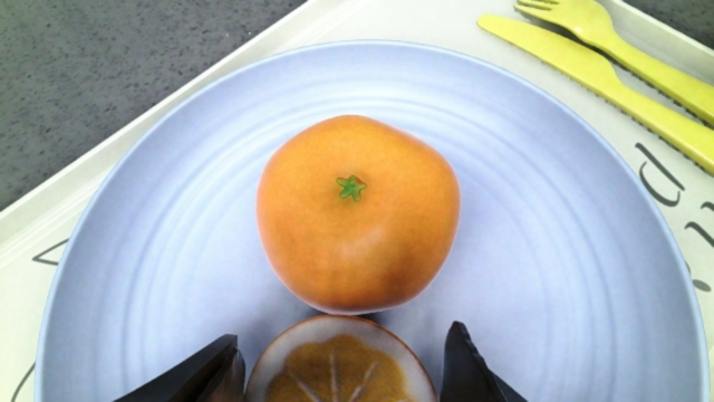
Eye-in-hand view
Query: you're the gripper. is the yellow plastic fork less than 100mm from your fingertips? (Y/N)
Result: N.
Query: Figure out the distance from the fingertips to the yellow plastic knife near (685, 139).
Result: The fingertips are 184mm from the yellow plastic knife.
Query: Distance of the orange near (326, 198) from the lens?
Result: It's about 118mm away.
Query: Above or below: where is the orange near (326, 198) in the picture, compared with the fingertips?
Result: The orange near (326, 198) appears above the fingertips in the picture.
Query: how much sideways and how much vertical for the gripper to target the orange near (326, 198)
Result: Correction is 5mm to the left and 50mm up.
